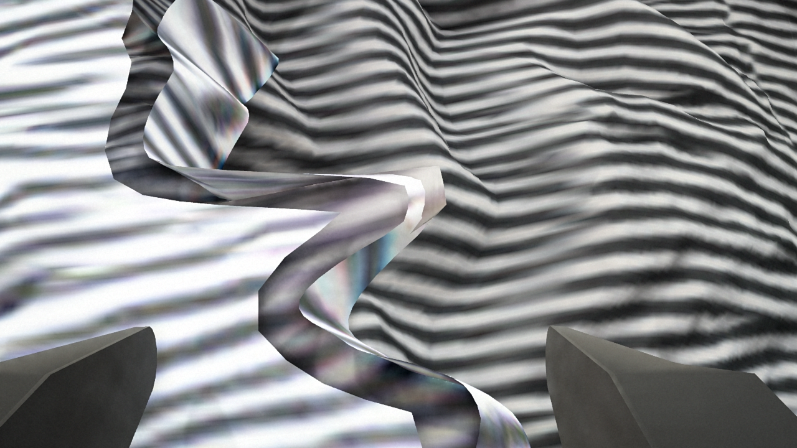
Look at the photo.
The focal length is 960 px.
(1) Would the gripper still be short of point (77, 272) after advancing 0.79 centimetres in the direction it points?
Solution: Yes.
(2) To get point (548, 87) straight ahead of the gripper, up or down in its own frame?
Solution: up
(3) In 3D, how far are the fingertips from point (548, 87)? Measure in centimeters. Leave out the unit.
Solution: 12.2
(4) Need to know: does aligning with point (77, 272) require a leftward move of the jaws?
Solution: Yes.
